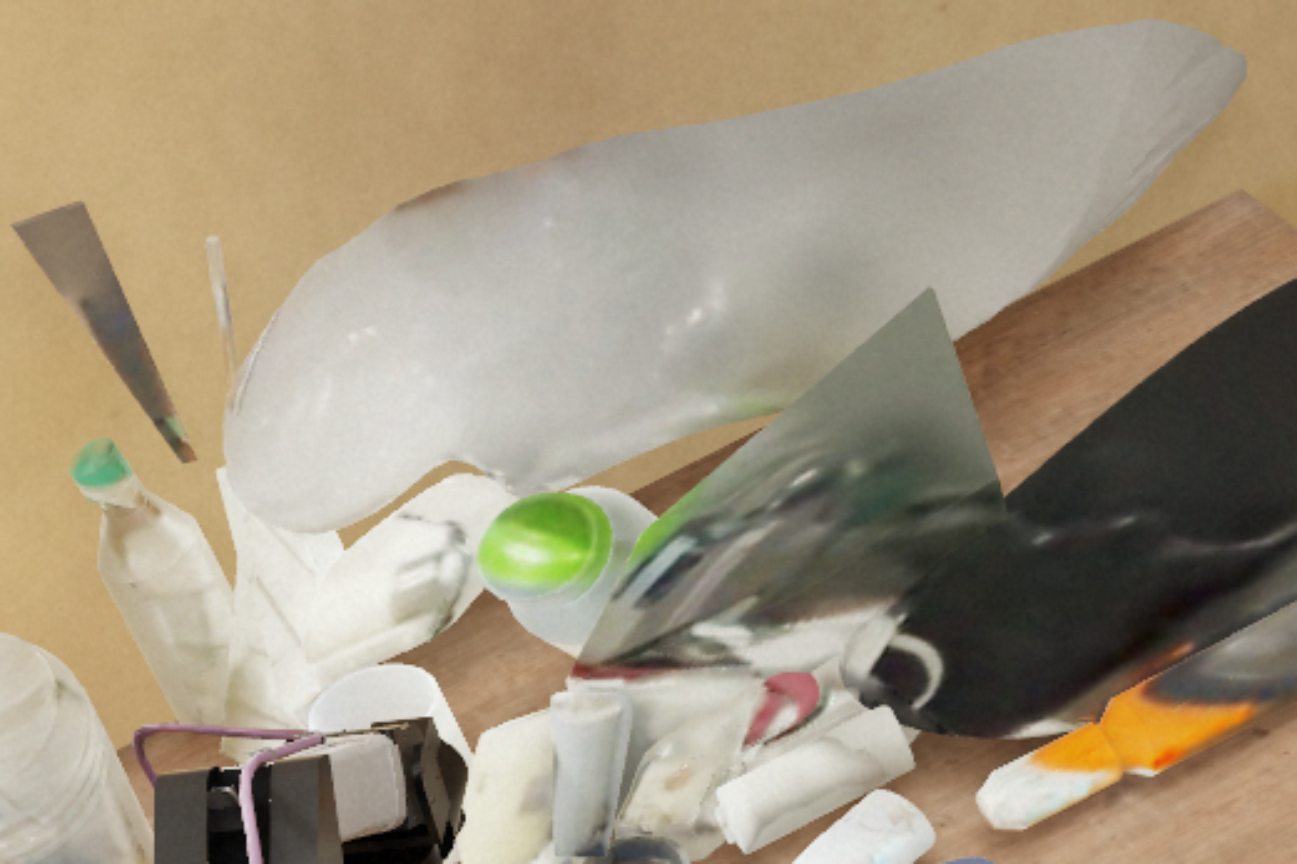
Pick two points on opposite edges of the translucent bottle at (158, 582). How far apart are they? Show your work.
Real span ≈ 7.0 cm
Edges: (116, 604), (213, 554)
Span in the image = sqrt((213 - 116)^2 + (604 - 554)^2) = 109 px
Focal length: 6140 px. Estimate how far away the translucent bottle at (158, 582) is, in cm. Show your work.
Distance = focal length * real span / span in the image = 6140 * 7.0 / 109 = 394.3 cm
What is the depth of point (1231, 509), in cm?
384.1
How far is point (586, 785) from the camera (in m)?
3.770
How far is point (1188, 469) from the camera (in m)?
3.864
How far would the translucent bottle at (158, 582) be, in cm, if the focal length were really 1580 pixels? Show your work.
Distance = focal length * real span / span in the image = 1580 * 7.0 / 109 = 101.5 cm
